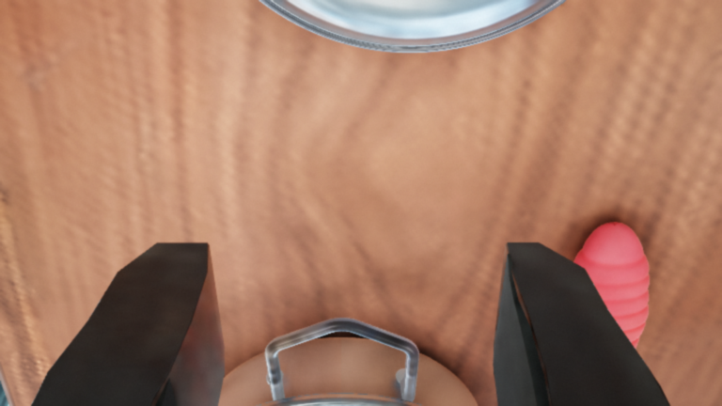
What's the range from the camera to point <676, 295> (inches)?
8.5
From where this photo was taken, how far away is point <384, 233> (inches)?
7.9
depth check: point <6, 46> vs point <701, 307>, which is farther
point <701, 307>
